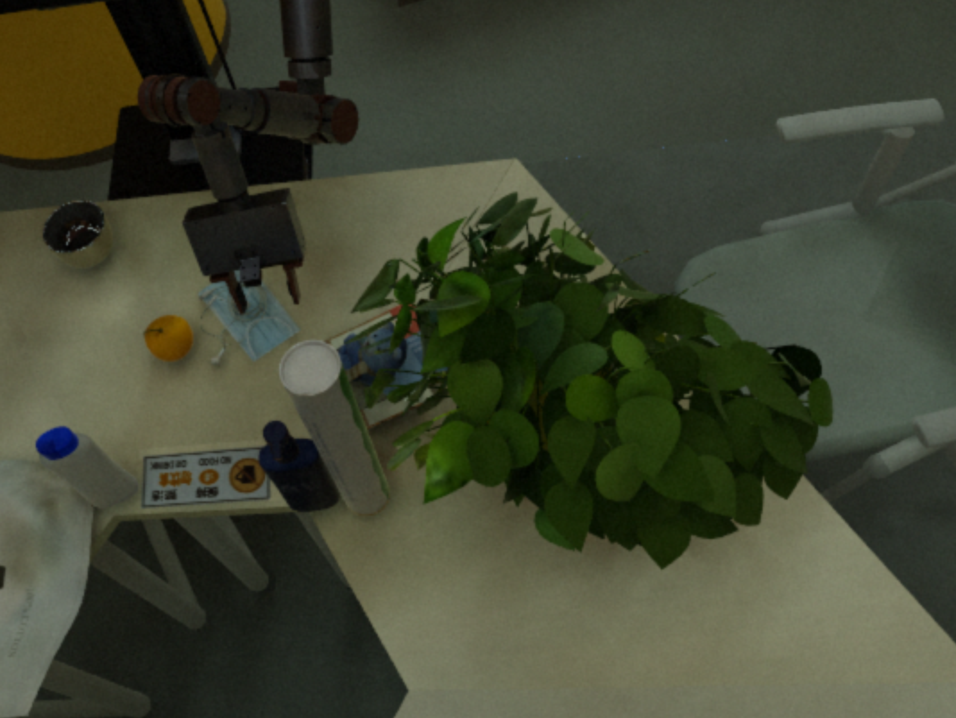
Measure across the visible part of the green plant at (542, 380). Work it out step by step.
True size ≈ 53.1 cm
Edge pixels: (376, 277), (760, 516)
Size in the image = sqrt((760 - 376)^2 + (516 - 277)^2) = 452 px
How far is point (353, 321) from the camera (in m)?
1.431
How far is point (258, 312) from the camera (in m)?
1.453
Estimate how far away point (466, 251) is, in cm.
145.1
